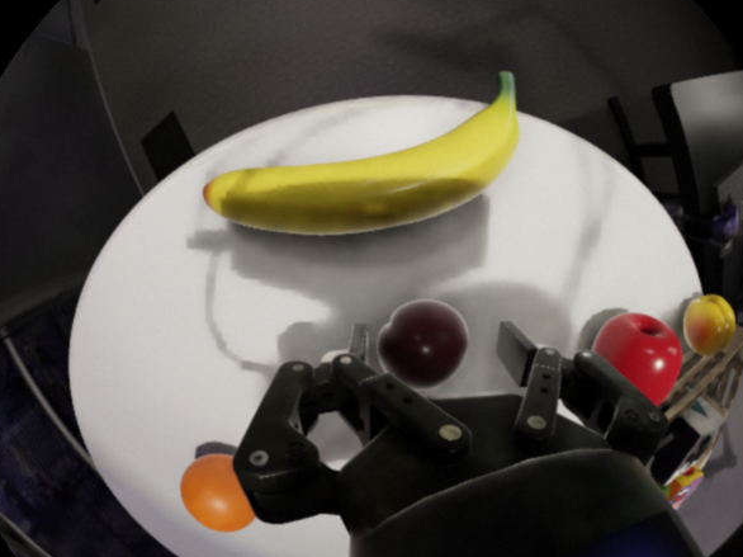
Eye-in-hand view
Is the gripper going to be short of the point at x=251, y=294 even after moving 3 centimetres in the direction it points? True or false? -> false
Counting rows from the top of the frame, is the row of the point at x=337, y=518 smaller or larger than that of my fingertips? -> The row number is larger for the point at x=337, y=518.
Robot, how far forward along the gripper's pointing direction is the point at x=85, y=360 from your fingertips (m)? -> Close to 0.008 metres.
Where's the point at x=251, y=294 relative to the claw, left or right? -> I'm going with left.
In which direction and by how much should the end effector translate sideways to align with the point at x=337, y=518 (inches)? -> Probably 2.9 inches left.
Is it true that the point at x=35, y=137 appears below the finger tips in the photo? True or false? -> False.
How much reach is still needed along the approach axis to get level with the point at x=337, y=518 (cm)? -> About 1.3 centimetres, forward only.
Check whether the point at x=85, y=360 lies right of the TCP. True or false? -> false
